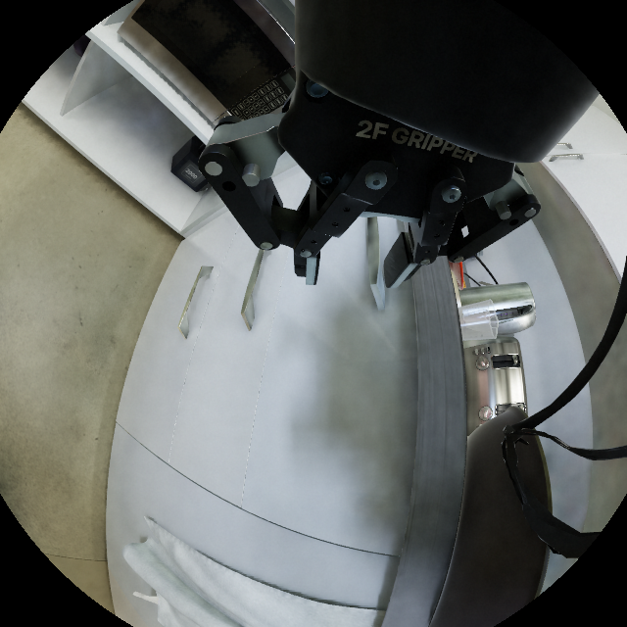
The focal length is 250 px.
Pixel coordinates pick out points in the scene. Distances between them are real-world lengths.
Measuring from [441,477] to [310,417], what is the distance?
0.15 meters

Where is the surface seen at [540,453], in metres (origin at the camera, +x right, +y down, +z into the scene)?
(0.151, 0.093, 0.097)

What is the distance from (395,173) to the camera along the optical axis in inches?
2.36

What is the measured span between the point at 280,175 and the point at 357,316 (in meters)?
0.51

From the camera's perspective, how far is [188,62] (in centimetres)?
30.9

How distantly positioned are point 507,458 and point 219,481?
1.053 ft

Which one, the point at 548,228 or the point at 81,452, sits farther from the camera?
the point at 548,228

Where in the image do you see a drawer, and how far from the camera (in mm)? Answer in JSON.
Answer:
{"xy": [158, 378], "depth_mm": 462}

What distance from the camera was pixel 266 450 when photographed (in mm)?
252

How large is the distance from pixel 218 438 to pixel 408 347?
0.27 meters

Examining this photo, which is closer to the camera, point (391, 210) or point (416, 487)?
point (391, 210)

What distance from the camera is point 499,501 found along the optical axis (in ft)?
0.31

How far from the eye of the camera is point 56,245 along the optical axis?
0.48 m

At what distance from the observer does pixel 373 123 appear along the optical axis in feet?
0.17

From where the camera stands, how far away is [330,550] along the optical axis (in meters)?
0.16

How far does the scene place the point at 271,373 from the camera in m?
0.30

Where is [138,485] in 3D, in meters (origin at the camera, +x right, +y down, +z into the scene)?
(-0.375, 0.368, 0.349)

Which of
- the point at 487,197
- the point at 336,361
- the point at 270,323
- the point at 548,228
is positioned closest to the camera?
the point at 487,197
